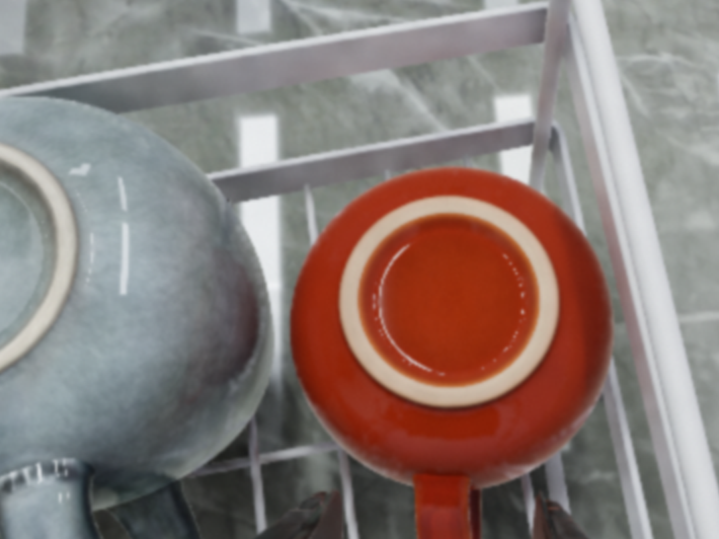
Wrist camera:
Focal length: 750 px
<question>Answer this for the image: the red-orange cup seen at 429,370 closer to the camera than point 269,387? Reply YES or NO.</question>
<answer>YES.</answer>
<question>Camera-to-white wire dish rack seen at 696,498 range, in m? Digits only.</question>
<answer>0.111</answer>
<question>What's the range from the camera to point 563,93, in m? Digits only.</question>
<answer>0.298</answer>
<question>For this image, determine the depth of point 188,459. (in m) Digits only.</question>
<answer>0.184</answer>
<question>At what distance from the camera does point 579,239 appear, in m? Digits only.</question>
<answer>0.177</answer>
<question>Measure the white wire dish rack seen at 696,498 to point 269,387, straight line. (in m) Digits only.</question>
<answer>0.189</answer>
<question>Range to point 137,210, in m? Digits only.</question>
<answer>0.164</answer>
